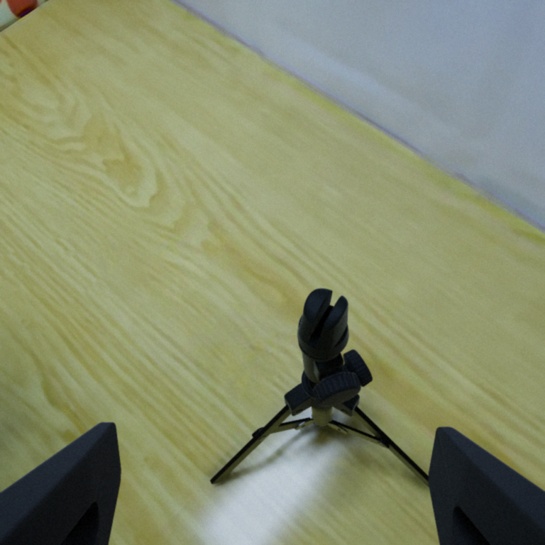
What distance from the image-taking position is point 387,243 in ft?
1.573

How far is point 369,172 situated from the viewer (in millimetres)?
515

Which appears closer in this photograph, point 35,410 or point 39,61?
point 35,410

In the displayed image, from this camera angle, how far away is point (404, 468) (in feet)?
1.298

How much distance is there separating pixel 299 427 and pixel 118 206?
0.263 meters

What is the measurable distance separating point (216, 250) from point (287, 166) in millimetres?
106

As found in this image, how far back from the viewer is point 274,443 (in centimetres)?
41.1

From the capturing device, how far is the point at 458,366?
1.396 ft

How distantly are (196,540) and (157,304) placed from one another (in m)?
0.182

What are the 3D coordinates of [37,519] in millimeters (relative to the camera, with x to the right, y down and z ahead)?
(-31, 33, 75)

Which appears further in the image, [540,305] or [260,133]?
[260,133]

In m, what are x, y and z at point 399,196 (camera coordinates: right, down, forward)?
(0.112, -0.067, 0.501)

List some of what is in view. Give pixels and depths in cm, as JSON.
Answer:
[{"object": "black tabletop tripod", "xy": [328, 389], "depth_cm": 26.6}]

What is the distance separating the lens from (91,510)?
0.100 m

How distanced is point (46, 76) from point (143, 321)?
320 mm

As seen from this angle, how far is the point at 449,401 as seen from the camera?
1.359 ft

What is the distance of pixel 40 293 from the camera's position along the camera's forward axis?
1.596 feet

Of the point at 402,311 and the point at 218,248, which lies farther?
the point at 218,248
